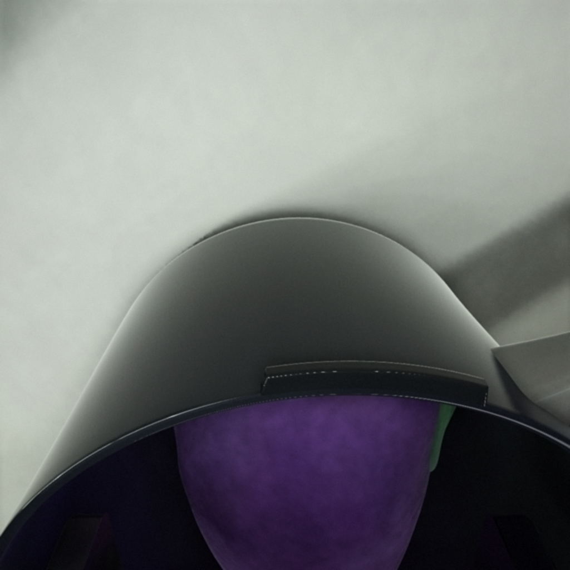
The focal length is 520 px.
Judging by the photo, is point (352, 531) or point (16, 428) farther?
point (16, 428)

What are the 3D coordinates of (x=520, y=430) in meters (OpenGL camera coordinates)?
(0.056, -0.035, -0.124)

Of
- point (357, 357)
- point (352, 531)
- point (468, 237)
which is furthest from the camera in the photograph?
point (468, 237)

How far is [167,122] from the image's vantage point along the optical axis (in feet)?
0.427

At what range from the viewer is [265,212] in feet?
0.462

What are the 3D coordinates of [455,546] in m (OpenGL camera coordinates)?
(0.047, -0.072, -0.143)

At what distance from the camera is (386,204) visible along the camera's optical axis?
0.457ft

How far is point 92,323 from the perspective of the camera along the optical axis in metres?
0.158

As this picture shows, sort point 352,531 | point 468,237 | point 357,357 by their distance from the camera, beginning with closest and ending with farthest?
point 357,357, point 352,531, point 468,237

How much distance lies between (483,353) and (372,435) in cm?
2.4

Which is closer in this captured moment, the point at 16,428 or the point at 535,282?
the point at 535,282

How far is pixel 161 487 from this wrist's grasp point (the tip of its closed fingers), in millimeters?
72

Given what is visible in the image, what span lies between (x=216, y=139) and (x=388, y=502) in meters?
0.093

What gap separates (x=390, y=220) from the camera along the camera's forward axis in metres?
0.142

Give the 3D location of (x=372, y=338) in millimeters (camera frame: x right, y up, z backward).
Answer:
(13, -8, -76)

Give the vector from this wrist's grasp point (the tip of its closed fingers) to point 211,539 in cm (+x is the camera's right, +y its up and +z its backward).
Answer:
(-1.8, -0.8, -0.5)

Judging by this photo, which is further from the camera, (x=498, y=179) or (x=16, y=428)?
(x=16, y=428)

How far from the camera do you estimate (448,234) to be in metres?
0.143

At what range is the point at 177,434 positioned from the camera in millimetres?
113

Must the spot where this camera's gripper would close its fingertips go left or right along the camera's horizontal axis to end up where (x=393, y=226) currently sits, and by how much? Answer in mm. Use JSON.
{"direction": "right", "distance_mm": 27}

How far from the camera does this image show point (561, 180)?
0.445 feet

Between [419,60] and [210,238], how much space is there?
66 millimetres

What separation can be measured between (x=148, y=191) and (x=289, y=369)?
0.090m

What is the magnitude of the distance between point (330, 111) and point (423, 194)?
0.033 meters

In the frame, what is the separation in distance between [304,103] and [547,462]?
10.0 cm

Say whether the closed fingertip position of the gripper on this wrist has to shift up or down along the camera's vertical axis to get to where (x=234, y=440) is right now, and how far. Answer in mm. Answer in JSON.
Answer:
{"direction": "up", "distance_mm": 17}

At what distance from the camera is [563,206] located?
0.139m
